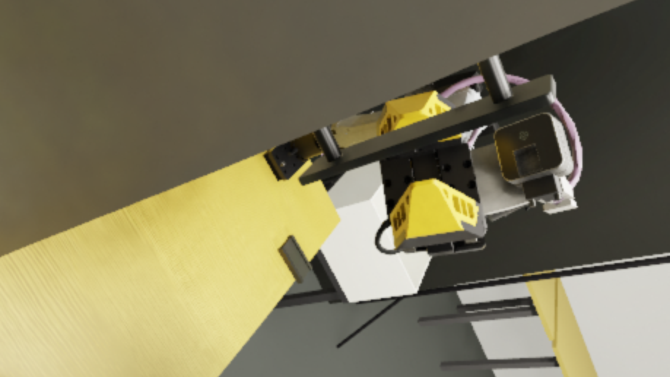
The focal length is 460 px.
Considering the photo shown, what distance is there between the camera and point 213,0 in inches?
7.26

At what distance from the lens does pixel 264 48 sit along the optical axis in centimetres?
18.6

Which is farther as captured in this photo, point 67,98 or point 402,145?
point 67,98

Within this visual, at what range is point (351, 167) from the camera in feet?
0.800

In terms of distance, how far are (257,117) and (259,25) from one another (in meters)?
0.040

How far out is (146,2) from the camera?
0.647 ft

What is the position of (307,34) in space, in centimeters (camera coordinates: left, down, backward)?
(1.1, -5.9, -17.6)

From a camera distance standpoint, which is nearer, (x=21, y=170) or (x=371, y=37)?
(x=371, y=37)

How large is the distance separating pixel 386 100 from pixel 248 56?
6.1 cm

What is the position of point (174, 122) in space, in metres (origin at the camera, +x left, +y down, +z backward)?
(0.079, -0.033, -0.225)

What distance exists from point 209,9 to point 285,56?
38mm

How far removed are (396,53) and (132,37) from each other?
125 mm

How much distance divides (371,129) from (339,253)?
67.3 cm

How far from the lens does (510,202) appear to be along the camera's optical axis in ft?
1.127

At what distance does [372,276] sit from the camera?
54.74 inches

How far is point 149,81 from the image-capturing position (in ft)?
0.715

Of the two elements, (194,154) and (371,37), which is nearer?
(371,37)

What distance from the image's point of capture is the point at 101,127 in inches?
9.73

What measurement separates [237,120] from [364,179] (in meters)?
1.278

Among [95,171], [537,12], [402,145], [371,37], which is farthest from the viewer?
[95,171]

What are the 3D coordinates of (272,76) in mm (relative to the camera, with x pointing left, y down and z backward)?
(26, -47, -191)

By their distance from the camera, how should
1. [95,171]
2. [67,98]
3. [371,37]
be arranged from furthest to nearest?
[95,171] > [67,98] > [371,37]

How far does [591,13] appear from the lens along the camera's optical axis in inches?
5.46
